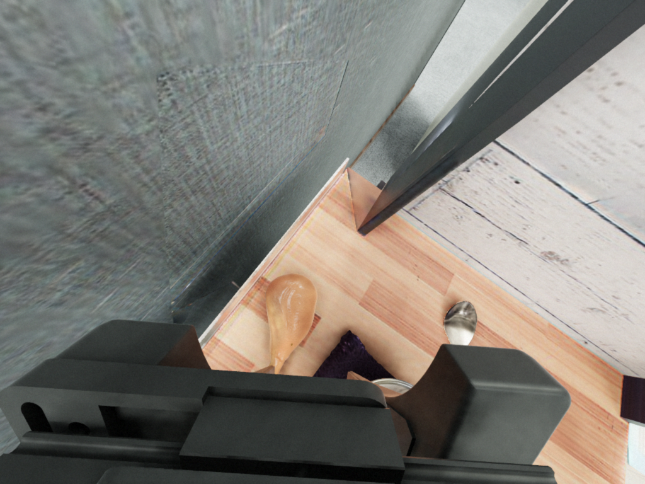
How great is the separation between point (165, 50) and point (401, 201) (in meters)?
0.153

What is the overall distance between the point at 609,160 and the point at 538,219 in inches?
2.19

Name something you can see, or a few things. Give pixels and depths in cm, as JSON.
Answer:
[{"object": "spoon", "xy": [463, 318], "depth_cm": 23.4}]

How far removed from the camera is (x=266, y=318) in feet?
0.659

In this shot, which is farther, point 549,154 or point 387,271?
point 387,271

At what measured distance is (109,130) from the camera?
0.090 meters

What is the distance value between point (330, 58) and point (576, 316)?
0.346 meters

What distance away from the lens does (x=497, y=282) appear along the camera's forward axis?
0.836 ft

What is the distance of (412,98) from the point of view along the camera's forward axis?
1.160m

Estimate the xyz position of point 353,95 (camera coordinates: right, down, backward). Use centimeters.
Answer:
(4.6, -22.2, -34.5)

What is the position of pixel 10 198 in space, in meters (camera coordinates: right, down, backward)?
(-0.105, -0.014, -0.077)

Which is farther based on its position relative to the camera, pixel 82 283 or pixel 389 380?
pixel 389 380

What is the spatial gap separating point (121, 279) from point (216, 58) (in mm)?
144

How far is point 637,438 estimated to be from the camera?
23.6 centimetres

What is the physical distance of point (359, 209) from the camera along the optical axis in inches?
9.93

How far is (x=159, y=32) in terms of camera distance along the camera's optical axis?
0.084 metres

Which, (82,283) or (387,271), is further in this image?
(387,271)

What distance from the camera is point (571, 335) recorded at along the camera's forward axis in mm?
253
